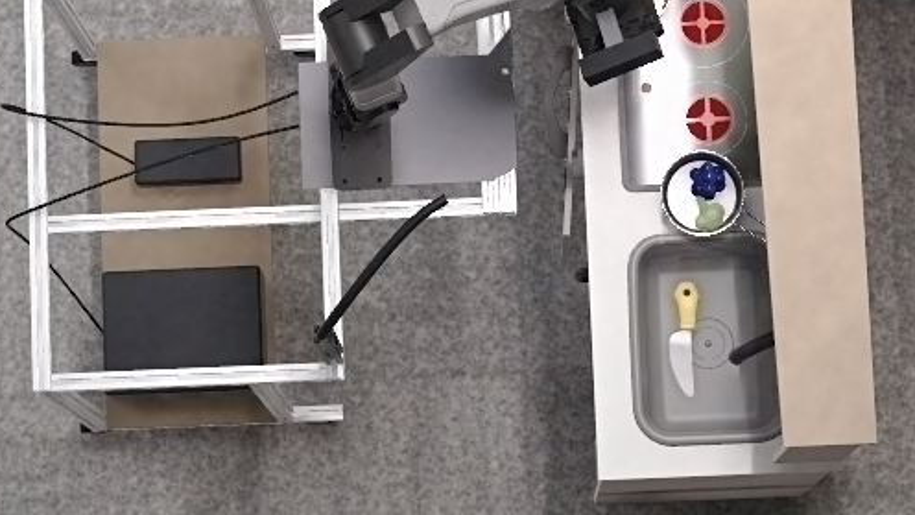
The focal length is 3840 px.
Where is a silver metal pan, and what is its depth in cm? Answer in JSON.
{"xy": [677, 185], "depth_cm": 446.2}
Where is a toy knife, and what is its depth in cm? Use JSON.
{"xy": [683, 301], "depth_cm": 449.5}
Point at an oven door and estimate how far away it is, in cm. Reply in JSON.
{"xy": [565, 56], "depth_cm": 464.8}
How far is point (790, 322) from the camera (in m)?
4.006
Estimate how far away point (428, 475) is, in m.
5.095
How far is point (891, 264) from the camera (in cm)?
513.0
